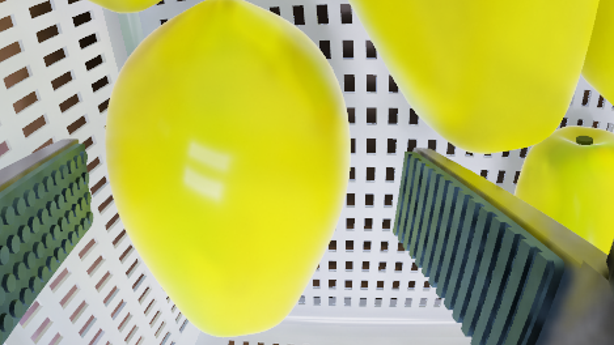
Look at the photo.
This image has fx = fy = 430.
the yellow papaya at [270, 167] aperture needed: 6 cm
the yellow papaya at [270, 167] depth (from camera): 9 cm
